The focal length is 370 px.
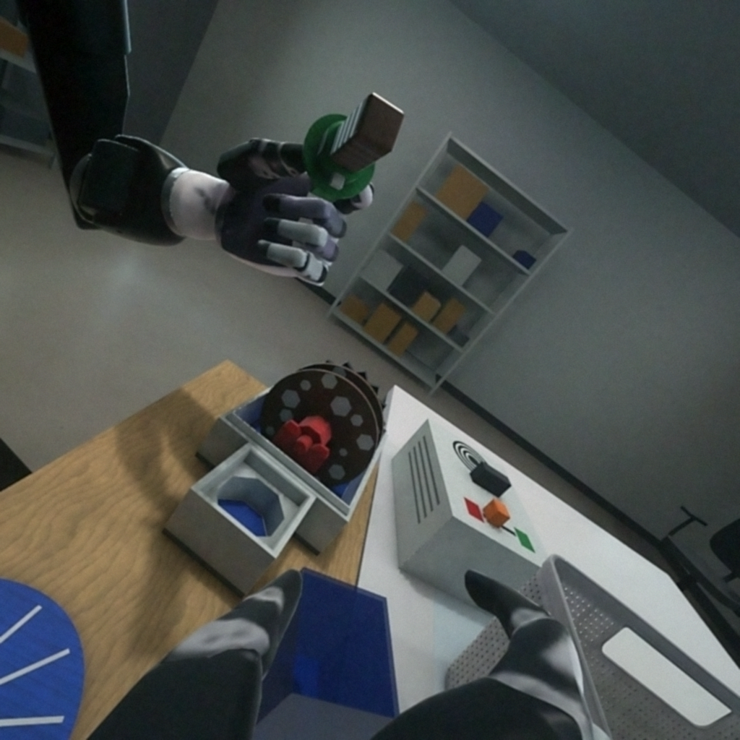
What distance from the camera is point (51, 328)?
4.472ft

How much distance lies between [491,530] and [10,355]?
59.46 inches

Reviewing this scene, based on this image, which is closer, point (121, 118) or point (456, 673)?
point (456, 673)

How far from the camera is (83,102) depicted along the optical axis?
38.9 cm

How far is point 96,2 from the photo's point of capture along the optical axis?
339 millimetres

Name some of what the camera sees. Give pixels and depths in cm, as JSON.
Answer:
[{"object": "grey box", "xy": [248, 501], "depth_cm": 30.0}, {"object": "green knob", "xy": [319, 134], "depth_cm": 20.6}, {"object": "brown striped block", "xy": [355, 136], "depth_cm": 16.0}]

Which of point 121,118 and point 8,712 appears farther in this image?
point 121,118

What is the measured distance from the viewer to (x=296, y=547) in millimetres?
306

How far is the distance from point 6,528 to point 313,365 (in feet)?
0.747

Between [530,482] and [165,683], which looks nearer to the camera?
[165,683]

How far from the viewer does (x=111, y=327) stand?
156.8 centimetres

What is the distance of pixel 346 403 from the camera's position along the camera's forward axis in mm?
324

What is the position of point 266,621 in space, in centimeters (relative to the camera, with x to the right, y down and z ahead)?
(-3.0, 7.2, 10.6)

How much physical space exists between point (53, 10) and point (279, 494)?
47.0 centimetres

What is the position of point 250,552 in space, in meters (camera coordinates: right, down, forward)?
(-0.075, 0.115, 0.235)

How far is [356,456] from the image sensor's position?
0.333 metres

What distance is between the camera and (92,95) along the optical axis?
388mm

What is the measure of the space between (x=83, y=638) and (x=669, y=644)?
1.258ft
